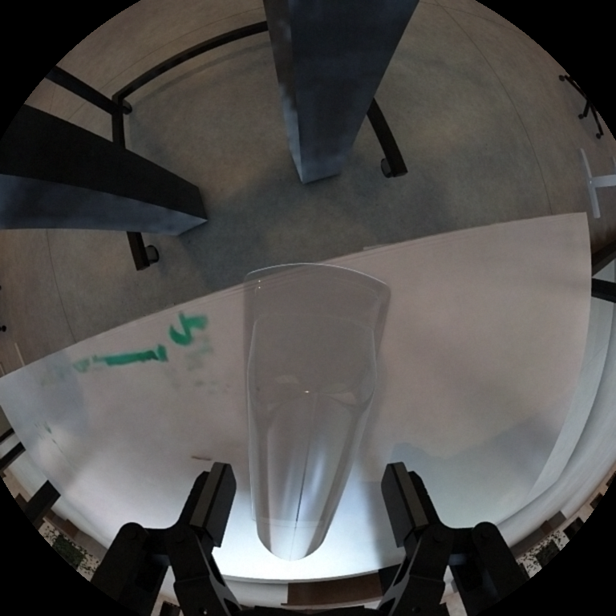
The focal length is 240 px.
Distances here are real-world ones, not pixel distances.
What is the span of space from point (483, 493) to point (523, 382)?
13.7 cm

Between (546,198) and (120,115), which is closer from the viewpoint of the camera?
(120,115)

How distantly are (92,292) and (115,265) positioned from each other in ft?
0.730

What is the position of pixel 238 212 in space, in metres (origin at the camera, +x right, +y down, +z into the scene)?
(-0.244, -0.337, 0.779)

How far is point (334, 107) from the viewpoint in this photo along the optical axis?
316 mm

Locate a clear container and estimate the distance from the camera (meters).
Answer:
(313, 348), 0.075 meters

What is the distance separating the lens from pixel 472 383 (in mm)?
110

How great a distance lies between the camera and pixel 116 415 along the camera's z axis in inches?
4.57

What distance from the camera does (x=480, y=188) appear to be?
744mm

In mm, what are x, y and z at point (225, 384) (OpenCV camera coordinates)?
(-40, 37, 108)

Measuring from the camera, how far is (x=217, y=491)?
7.2 cm

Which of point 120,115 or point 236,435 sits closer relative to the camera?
point 236,435

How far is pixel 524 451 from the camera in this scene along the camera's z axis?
130 mm

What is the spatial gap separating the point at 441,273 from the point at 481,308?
0.105ft

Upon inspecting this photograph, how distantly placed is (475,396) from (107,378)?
223mm

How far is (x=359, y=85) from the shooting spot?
25.7cm

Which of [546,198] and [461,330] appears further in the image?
[546,198]

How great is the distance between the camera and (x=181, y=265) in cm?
81.8
